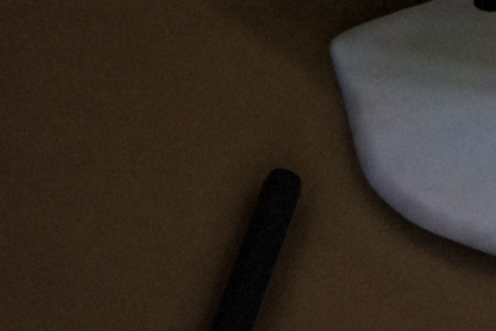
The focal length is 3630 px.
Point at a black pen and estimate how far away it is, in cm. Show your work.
Position in the image: (260, 261)
Edge pixels: (216, 310), (255, 324)
Size in pixels = √((255 − 216)² + (324 − 310)²) = 41 px
True size ≈ 1.1 cm
Distance from the camera = focal length × true size ÷ size in pixels = 3630 × 1.1 ÷ 41 = 97.4 cm
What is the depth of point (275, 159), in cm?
99.1
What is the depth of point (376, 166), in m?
0.983
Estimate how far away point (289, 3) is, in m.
1.015
